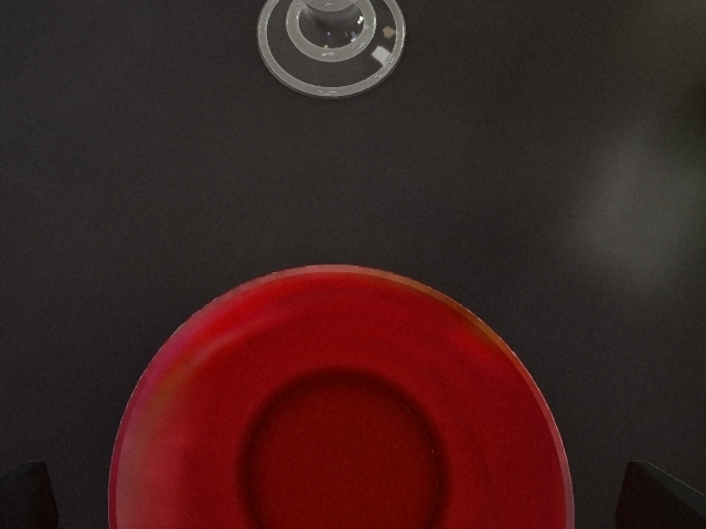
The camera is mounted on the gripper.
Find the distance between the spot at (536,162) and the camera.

roughly 21.3 cm

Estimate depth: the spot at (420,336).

roughly 12.8 cm

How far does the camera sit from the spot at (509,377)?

roughly 10.8 cm

